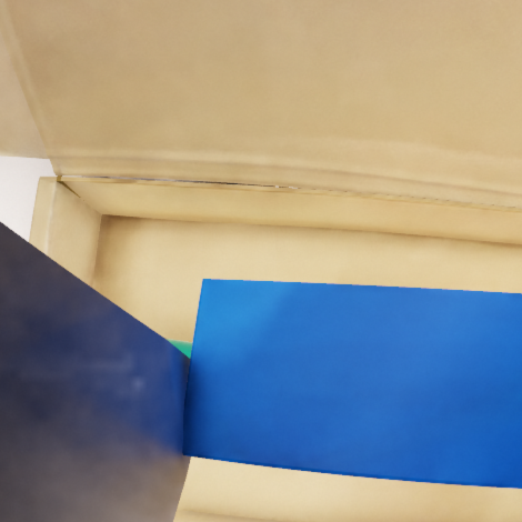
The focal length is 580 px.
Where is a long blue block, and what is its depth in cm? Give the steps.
Pixel: (278, 353)
Endpoints: (387, 479), (399, 286)
Size in the image = √((399 - 387)² + (479 - 286)²) = 193 px
Actual size ≈ 2.6 cm
Distance from the camera = focal length × actual size / size in the image = 580 × 2.6 / 193 = 7.8 cm
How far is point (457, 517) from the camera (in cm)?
20.9
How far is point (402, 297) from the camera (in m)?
0.080
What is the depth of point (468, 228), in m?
0.198
